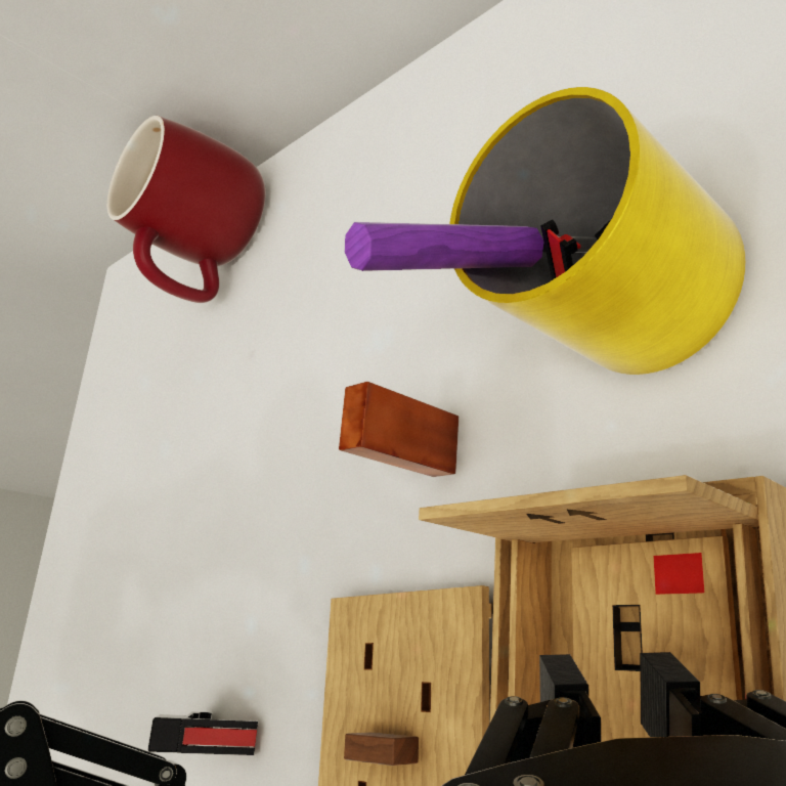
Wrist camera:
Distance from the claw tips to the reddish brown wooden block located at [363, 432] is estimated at 5.9 in.
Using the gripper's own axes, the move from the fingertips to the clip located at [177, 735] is 6.6 in to the left, 3.9 in down and 7.6 in forward.
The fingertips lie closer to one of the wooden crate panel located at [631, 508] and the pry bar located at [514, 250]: the wooden crate panel.
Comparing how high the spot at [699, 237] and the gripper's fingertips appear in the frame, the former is higher.
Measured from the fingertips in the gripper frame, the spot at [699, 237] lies 1.8 in to the right, 5.0 in up and 2.2 in forward.
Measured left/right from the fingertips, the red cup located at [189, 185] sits 7.8 in to the left.
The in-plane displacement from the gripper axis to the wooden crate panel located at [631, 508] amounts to 0.4 in to the right and 1.7 in up.
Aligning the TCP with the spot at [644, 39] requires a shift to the right.
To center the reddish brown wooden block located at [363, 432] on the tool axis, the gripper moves 2.7 in to the left and 2.3 in up.
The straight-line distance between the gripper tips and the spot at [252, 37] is 17.4 in.
